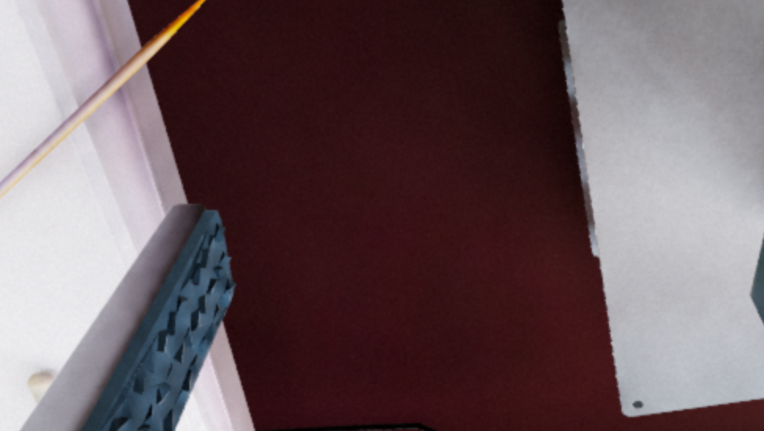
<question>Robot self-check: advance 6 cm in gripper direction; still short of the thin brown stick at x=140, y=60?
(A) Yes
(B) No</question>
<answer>A</answer>
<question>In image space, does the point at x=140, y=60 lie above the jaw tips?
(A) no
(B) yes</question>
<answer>B</answer>
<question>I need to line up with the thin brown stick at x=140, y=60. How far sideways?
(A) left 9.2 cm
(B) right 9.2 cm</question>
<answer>A</answer>
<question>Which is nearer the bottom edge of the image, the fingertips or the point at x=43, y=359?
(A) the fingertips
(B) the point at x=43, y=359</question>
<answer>B</answer>
